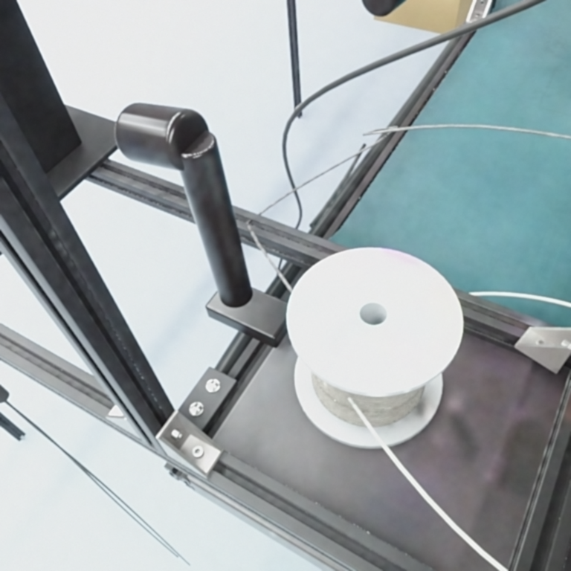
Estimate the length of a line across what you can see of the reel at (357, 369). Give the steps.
Physical span ≈ 12.4 cm
Opposite edges: (334, 439), (398, 252)
Apparent span = √((398 − 334)² + (439 − 252)²) = 198 px
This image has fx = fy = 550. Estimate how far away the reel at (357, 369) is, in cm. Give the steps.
Depth = focal length × physical span ÷ apparent span = 550 × 12.4 ÷ 198 = 34.4 cm
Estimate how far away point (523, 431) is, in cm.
34.5
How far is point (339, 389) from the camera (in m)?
0.324
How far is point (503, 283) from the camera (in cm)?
40.9
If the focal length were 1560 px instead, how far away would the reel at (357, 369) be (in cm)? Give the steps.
Depth = focal length × physical span ÷ apparent span = 1560 × 12.4 ÷ 198 = 97.7 cm
